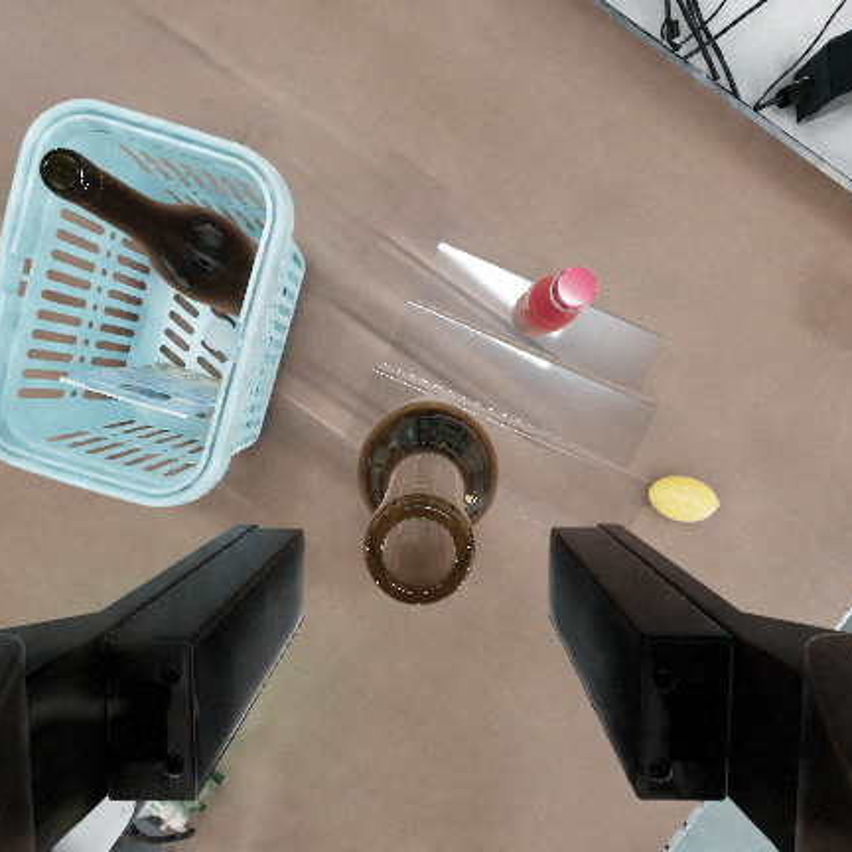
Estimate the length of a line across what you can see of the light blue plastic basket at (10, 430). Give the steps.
Actual size ≈ 32.4 cm
Edge pixels: (85, 488), (186, 126)
Size in the image = sqrt((186 - 85)^2 + (488 - 126)^2) = 376 px
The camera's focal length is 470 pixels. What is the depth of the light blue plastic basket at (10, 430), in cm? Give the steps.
Distance from the camera = focal length * actual size / size in the image = 470 * 32.4 / 376 = 40.5 cm
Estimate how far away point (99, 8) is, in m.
0.556
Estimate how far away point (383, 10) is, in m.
0.557
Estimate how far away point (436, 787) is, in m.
0.621
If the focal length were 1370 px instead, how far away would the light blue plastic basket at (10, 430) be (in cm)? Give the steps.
Distance from the camera = focal length * actual size / size in the image = 1370 * 32.4 / 376 = 118.1 cm
